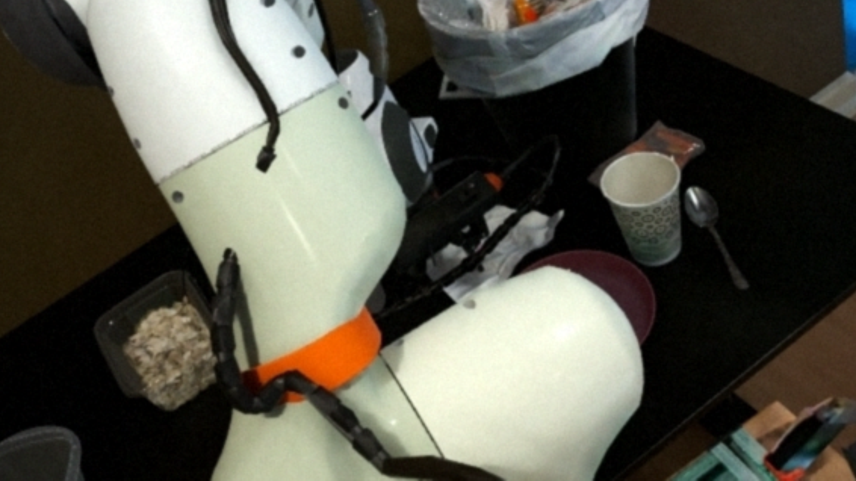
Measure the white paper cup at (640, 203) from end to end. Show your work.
Real size ≈ 13.2 cm
Endpoints: (640, 151), (640, 262)
Apparent size = 262 − 151 = 111 px
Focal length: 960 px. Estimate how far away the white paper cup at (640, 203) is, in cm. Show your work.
Depth = focal length × real size ÷ apparent size = 960 × 13.2 ÷ 111 = 114.2 cm
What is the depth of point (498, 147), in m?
1.380
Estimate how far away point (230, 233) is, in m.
0.464
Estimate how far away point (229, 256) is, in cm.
46.6
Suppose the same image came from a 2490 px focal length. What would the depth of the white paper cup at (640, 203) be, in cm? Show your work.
Depth = focal length × real size ÷ apparent size = 2490 × 13.2 ÷ 111 = 296.1 cm
